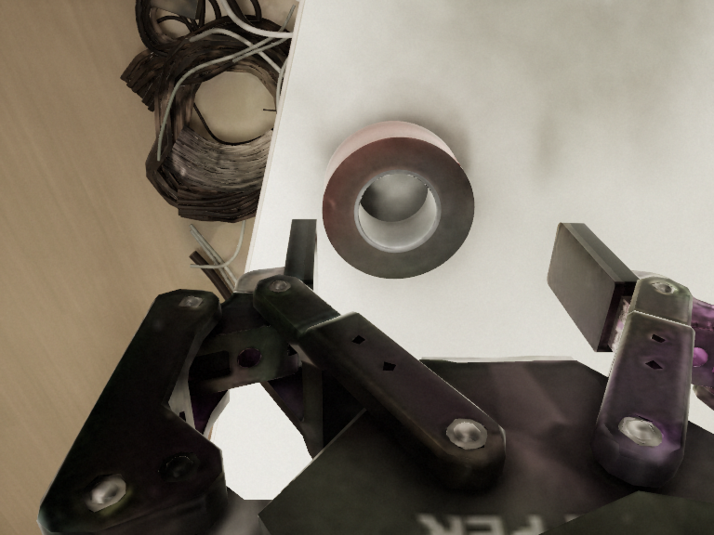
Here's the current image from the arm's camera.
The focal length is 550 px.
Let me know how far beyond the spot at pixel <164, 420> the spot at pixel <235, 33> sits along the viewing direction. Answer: 72.4 cm.
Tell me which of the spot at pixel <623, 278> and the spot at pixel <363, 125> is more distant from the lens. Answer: The spot at pixel <363, 125>.
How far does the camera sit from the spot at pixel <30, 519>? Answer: 135.0 cm.
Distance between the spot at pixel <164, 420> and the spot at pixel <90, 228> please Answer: 103.1 cm.
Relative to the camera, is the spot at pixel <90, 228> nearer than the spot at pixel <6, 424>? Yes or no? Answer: Yes.
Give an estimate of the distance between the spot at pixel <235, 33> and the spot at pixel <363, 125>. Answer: 70.3 cm.
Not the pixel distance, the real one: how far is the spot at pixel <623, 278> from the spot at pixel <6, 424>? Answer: 140.8 cm.
